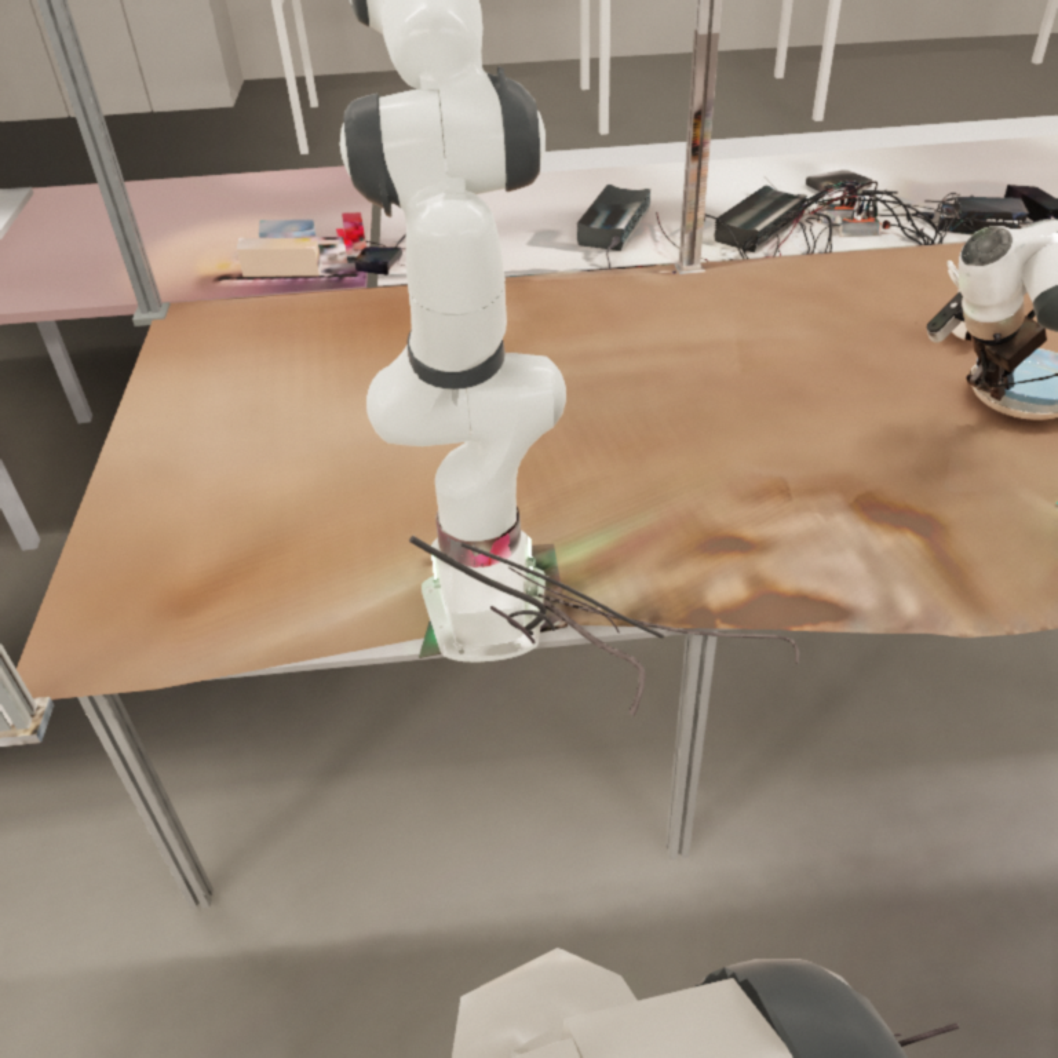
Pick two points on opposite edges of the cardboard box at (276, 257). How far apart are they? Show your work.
Real size ≈ 19.0 cm
Edges: (238, 257), (320, 257)
Size in the image = 320 - 238 = 82 px
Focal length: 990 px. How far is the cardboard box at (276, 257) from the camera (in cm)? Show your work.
Depth = focal length · real size / size in the image = 990 · 19.0 / 82 = 229.4 cm
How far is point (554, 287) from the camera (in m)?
2.212
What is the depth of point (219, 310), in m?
2.191
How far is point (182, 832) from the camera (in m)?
1.790
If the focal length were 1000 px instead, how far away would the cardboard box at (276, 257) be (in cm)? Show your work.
Depth = focal length · real size / size in the image = 1000 · 19.0 / 82 = 231.7 cm
